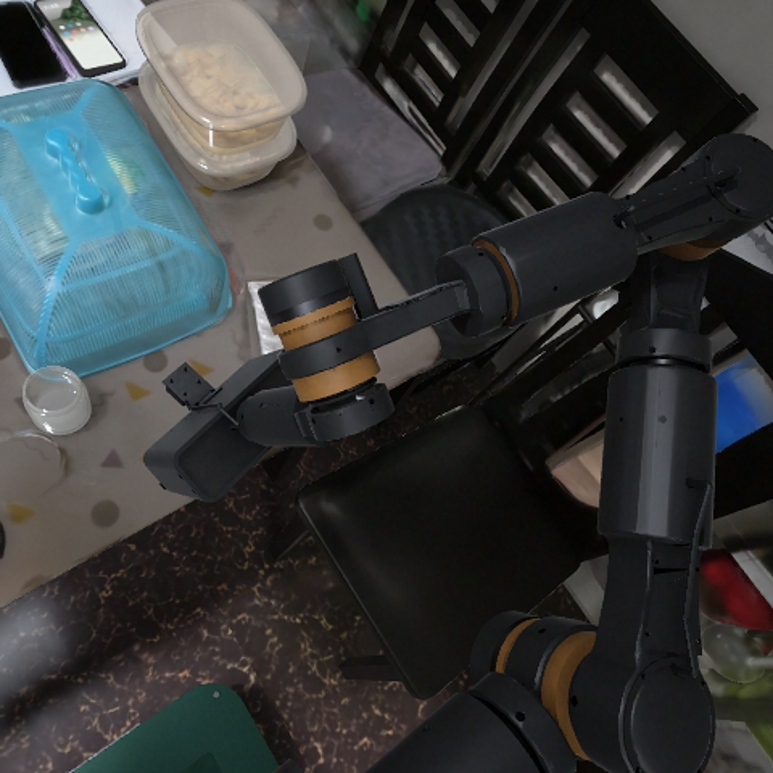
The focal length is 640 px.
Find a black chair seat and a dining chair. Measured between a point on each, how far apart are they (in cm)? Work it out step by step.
Black chair seat: pixel (395, 532), depth ≈ 113.9 cm
Dining chair: pixel (654, 62), depth ≈ 112.6 cm
Difference in the image plane ≈ 94.0 cm
Depth difference = 113.9 - 112.6 = 1.3 cm
Distance = √(difference in the image plane² + depth difference²) = √(94.0² + 1.3²) = 94.0 cm
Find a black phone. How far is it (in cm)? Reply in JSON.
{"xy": [39, 62], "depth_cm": 97.4}
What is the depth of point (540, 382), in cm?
114.3
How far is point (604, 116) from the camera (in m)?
1.231
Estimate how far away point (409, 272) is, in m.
1.399
